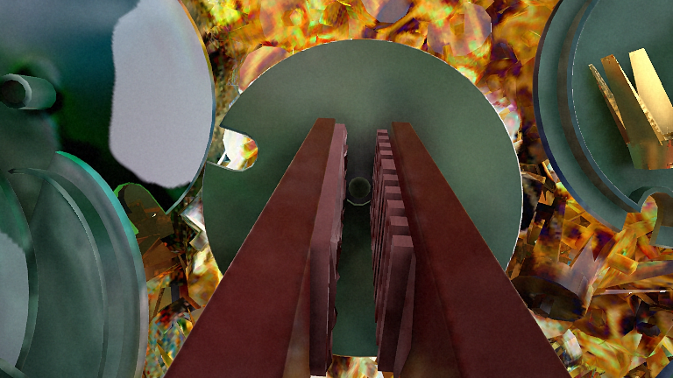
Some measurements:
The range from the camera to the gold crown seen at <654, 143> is 2.9 in.
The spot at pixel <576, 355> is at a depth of 4.1 in.
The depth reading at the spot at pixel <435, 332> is 1.2 in.
